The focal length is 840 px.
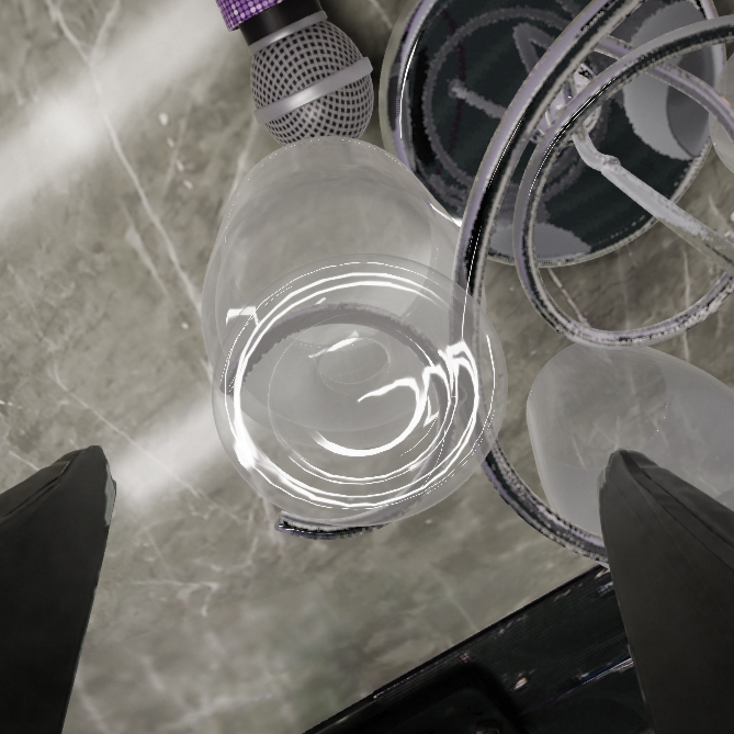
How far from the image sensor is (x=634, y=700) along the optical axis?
0.501m

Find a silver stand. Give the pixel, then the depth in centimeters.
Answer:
(599, 97), 20.3 centimeters

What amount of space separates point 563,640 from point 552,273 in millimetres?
219

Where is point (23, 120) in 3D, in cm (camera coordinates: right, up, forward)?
(-14.9, 10.7, 36.5)

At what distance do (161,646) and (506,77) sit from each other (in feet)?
1.166

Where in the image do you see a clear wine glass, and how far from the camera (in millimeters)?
(324, 425), 158 millimeters

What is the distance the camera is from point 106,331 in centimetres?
40.4

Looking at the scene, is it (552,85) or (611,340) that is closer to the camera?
(552,85)

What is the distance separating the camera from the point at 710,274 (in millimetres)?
404

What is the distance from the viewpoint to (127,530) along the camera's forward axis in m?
0.449

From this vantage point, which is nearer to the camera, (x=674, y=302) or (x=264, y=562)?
(x=674, y=302)

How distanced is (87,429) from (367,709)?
9.28 inches

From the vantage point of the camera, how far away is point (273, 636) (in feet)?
1.575

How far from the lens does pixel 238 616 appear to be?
47.3 cm

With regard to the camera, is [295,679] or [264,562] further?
[295,679]

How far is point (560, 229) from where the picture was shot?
37.0cm

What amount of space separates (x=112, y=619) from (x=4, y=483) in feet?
0.329

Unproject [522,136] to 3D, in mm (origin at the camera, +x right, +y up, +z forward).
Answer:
(26, 38, 141)

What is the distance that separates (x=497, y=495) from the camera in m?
0.448
